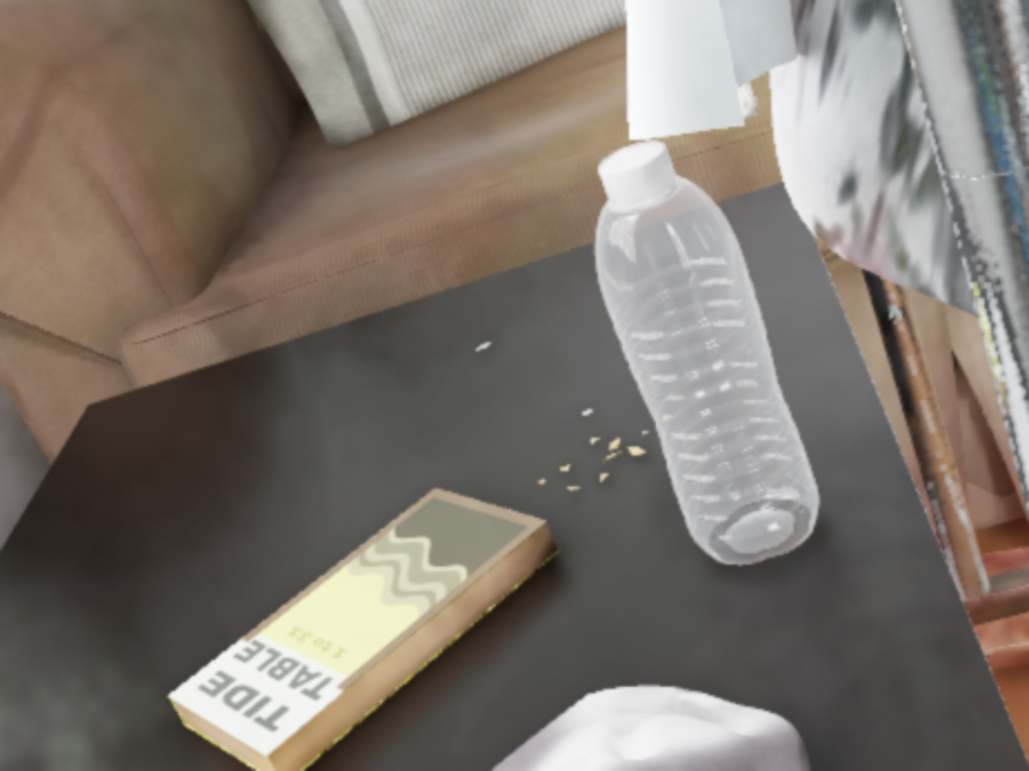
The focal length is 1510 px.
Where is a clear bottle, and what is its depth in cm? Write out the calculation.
Position in the image: (741, 505)
Opposite edges: (642, 396), (771, 353)
Size in the image = √((771 − 642)² + (396 − 353)²) = 136 px
True size ≈ 5.8 cm
Depth = focal length × true size ÷ size in the image = 1510 × 5.8 ÷ 136 = 64.4 cm
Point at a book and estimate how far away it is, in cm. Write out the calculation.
Position in the image: (432, 574)
Opposite edges: (218, 746), (518, 513)
Size in the image = √((518 − 218)² + (746 − 513)²) = 380 px
True size ≈ 18.0 cm
Depth = focal length × true size ÷ size in the image = 1510 × 18.0 ÷ 380 = 71.5 cm
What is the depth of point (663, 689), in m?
0.577
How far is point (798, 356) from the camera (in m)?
0.833
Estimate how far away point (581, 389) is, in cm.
88.9
